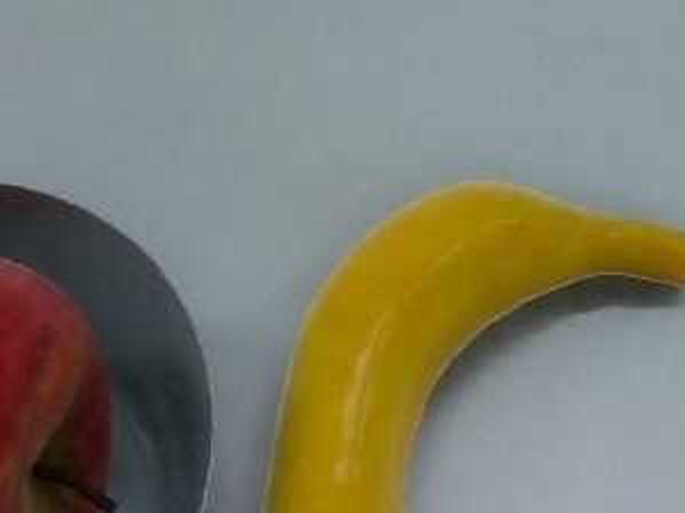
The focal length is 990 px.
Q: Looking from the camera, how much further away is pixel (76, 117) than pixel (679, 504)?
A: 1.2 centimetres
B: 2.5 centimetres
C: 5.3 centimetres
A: C
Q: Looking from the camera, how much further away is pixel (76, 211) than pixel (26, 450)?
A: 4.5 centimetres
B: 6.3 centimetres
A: A
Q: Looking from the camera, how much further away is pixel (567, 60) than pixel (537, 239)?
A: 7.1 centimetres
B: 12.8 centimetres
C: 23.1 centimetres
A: A
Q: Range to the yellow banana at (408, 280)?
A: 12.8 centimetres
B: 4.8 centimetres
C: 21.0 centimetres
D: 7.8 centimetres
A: C
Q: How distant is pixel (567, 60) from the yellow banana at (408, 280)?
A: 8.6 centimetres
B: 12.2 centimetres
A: B
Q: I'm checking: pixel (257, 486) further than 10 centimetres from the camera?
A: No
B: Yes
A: B
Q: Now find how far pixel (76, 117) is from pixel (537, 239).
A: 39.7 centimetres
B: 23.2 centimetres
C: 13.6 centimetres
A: C
